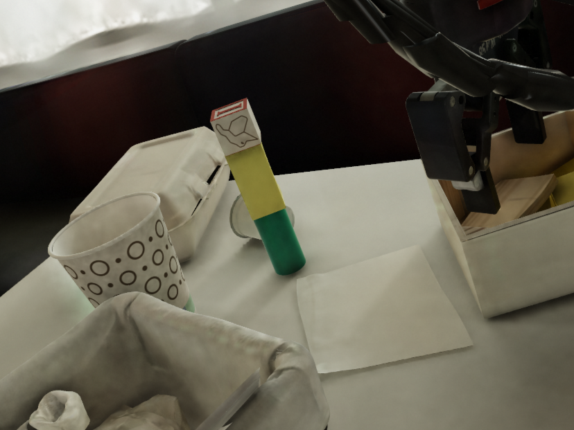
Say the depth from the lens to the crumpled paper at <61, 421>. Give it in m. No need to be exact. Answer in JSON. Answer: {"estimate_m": 0.34}
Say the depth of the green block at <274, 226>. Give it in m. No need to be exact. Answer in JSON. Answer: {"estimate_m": 0.52}
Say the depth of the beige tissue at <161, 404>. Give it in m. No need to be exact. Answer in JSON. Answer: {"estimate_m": 0.39}
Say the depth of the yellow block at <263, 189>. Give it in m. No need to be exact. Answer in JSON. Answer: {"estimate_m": 0.50}
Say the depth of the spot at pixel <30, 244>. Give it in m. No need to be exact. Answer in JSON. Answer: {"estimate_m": 1.63}
